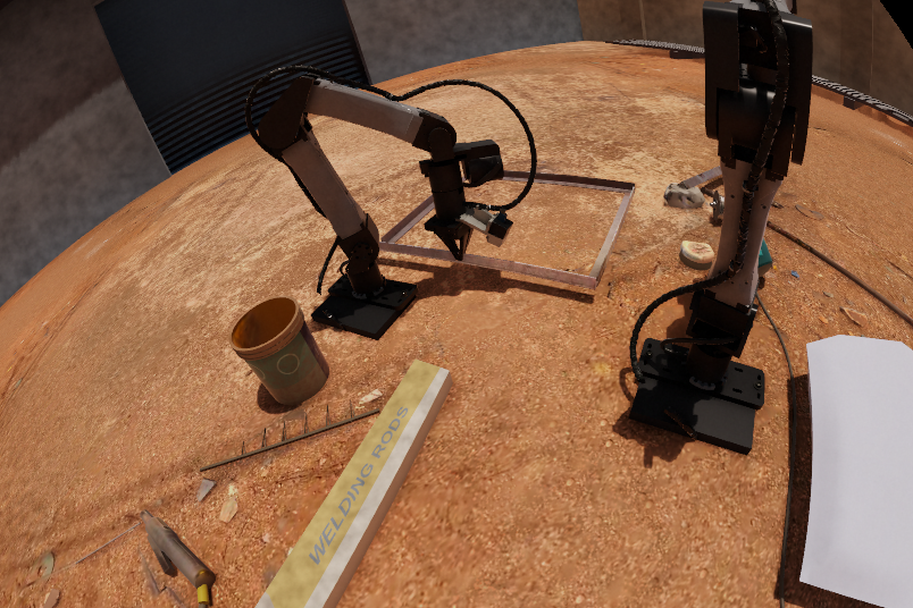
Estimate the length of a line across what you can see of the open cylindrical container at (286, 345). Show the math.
Physical size ≈ 11.3 cm
Opposite edges: (253, 371), (311, 332)
Size in the image = √((311 − 253)² + (371 − 332)²) = 70 px
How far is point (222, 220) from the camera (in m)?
1.574
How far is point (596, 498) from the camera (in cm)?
42.6
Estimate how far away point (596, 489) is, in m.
0.434
